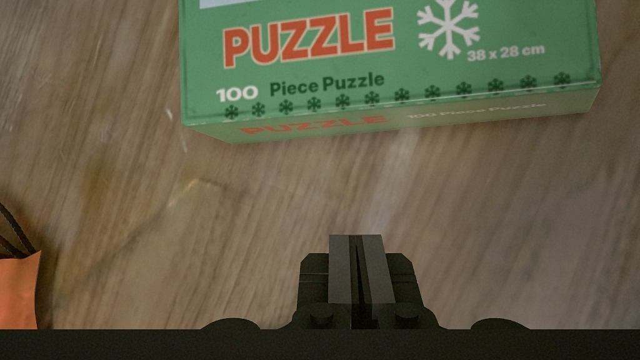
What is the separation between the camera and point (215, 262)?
13.37 inches

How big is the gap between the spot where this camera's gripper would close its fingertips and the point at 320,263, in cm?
1.2

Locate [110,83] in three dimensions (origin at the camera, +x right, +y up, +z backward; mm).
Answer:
(-101, 47, -363)

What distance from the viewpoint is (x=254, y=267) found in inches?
13.17

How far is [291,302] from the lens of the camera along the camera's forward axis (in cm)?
32.8

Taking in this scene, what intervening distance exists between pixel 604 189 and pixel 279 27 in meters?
0.14

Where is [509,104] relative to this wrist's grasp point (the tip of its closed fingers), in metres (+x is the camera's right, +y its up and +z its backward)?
(0.060, 0.053, -0.082)

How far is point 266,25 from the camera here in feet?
0.94

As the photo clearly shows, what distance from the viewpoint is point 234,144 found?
343mm

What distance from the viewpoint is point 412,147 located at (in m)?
0.32

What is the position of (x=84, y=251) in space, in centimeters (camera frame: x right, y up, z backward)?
(-11.3, -3.4, -35.8)

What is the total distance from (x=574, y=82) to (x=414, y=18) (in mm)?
60

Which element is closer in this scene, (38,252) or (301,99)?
(301,99)

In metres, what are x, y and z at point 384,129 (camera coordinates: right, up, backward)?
(0.028, 0.021, -0.319)

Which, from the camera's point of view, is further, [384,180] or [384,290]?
[384,180]

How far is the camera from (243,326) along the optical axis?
14.9 centimetres

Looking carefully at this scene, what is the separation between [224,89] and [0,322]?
0.495 feet

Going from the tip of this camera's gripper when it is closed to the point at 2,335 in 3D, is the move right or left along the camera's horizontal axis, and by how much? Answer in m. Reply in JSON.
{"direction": "left", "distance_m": 0.022}

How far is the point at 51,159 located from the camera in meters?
0.37

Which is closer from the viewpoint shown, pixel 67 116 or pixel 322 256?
pixel 322 256

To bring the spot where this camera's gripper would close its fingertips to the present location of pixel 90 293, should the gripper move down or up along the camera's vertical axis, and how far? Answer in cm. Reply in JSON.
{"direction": "down", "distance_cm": 2.8}

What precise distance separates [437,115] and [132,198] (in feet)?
0.50

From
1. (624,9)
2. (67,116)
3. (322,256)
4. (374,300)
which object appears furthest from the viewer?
(67,116)

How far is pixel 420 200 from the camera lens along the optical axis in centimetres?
31.7

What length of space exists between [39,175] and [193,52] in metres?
0.13

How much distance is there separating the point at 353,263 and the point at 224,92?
0.431 feet

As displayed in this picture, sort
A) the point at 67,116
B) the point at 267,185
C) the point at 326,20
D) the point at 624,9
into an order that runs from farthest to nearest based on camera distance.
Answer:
the point at 67,116, the point at 267,185, the point at 624,9, the point at 326,20
